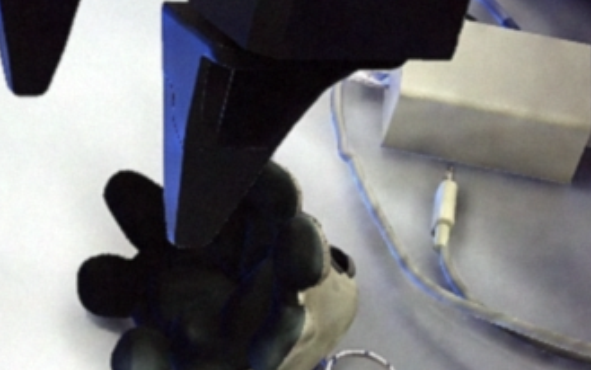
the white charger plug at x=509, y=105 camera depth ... 92 cm.
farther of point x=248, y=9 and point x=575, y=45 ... Point x=575, y=45.
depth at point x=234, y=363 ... 81 cm.
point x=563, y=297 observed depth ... 91 cm.
